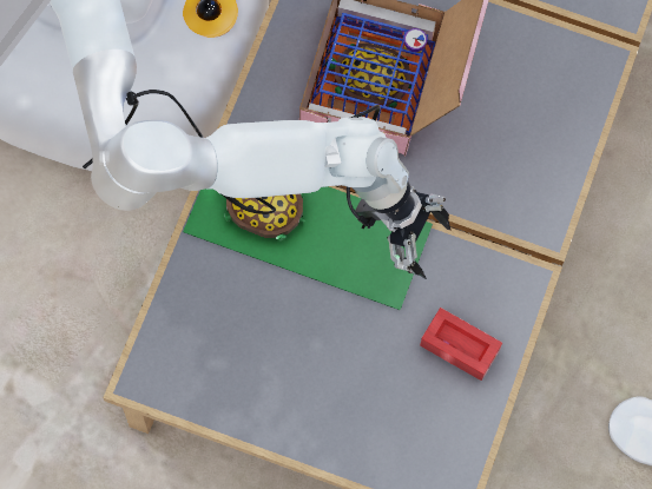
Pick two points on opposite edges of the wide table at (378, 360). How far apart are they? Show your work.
Actual size ≈ 61.9 cm
Endpoints: (153, 280), (512, 408)
Size in the image = √((512 − 153)² + (408 − 280)²) = 381 px
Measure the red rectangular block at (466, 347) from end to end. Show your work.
Actual size ≈ 11.7 cm
Endpoints: (429, 325), (492, 362)
Size in the image = √((492 − 429)² + (362 − 325)²) = 73 px
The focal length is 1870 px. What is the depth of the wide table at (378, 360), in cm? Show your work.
Distance from the camera = focal length × actual size / size in the image = 1870 × 61.9 / 381 = 303.8 cm
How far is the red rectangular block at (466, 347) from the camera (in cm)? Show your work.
Distance from the camera = focal length × actual size / size in the image = 1870 × 11.7 / 73 = 299.7 cm
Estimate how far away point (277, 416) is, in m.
2.992
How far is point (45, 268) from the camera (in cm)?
330.2
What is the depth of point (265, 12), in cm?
332.0
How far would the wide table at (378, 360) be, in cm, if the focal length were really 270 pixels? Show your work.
Distance from the camera = focal length × actual size / size in the image = 270 × 61.9 / 381 = 43.9 cm
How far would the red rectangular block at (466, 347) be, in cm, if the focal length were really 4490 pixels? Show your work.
Distance from the camera = focal length × actual size / size in the image = 4490 × 11.7 / 73 = 719.6 cm
